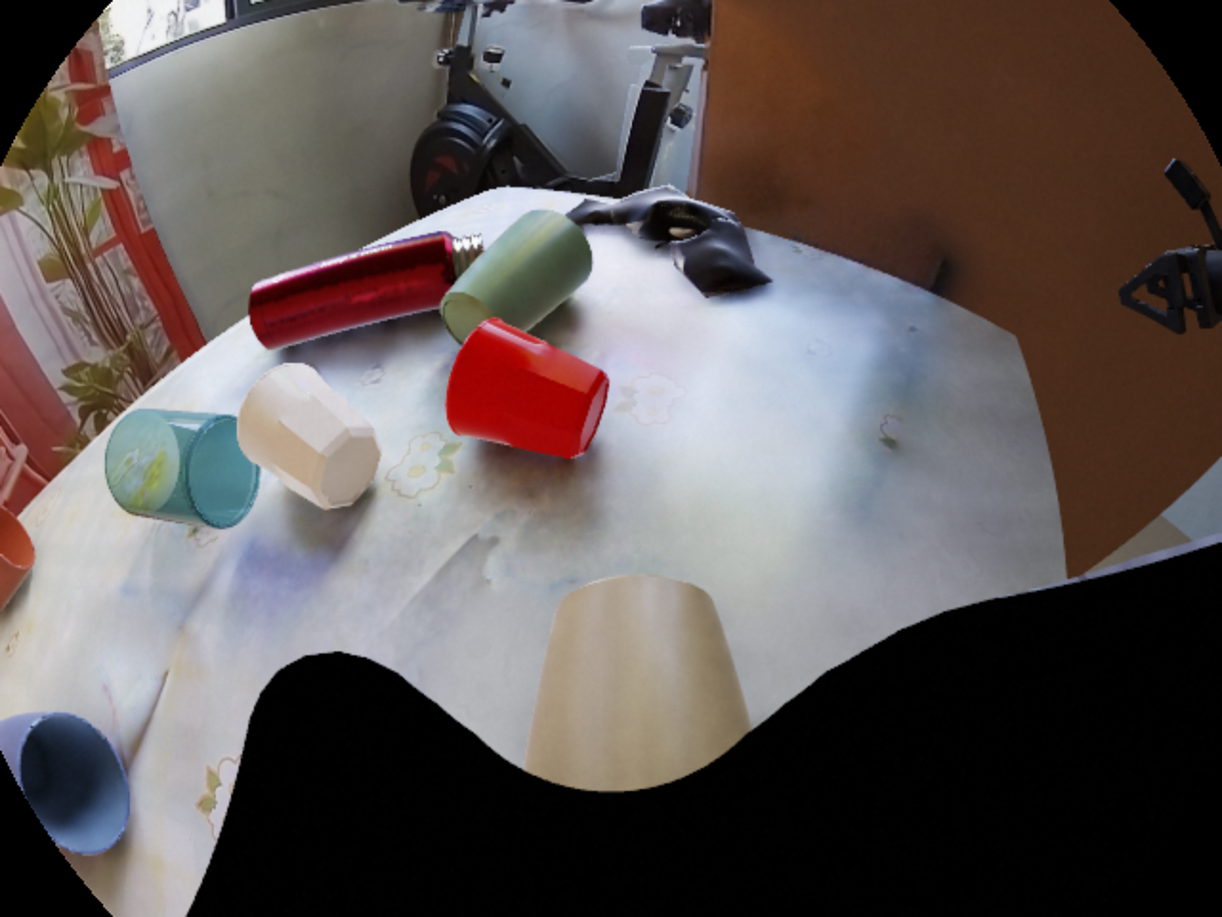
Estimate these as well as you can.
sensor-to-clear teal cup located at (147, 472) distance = 161 mm
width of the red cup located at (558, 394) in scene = 53 mm
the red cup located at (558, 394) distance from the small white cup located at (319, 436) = 115 mm
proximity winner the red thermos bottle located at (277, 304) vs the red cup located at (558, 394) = the red cup
